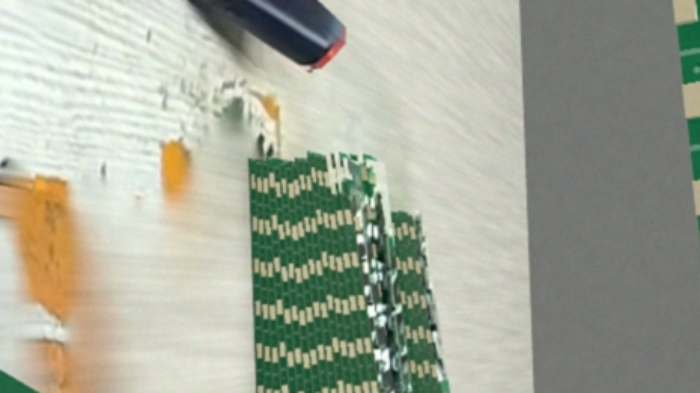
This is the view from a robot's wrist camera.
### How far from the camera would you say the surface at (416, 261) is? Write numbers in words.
Eighty-five centimetres.

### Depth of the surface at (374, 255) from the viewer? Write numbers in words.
Seventy-five centimetres.

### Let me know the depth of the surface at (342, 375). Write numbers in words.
Seventy-two centimetres.

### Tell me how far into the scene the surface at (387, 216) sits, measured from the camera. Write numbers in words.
Seventy-eight centimetres.

